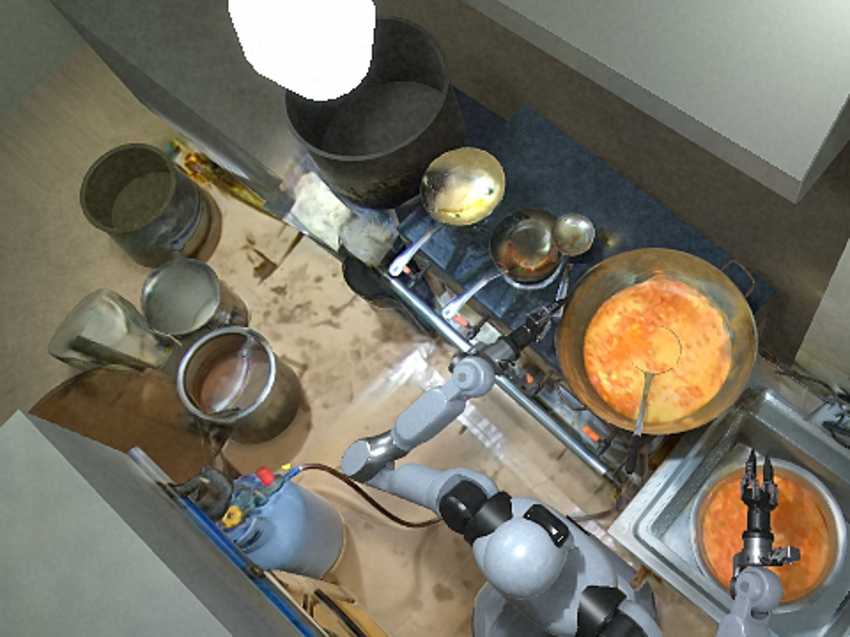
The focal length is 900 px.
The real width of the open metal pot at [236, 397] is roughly 1.2 ft.
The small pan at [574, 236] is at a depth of 7.6 ft.
